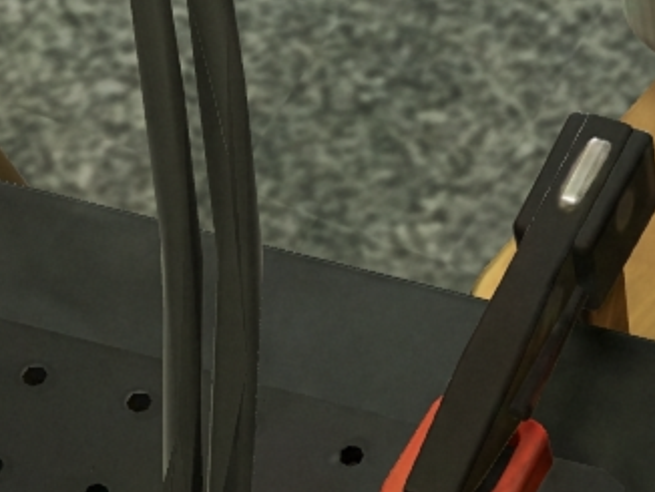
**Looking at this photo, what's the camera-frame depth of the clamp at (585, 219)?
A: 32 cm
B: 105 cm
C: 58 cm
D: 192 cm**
B

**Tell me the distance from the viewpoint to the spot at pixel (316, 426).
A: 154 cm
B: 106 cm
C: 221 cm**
B

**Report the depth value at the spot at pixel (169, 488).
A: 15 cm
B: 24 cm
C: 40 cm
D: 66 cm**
D

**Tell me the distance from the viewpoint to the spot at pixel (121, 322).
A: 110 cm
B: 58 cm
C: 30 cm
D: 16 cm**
A

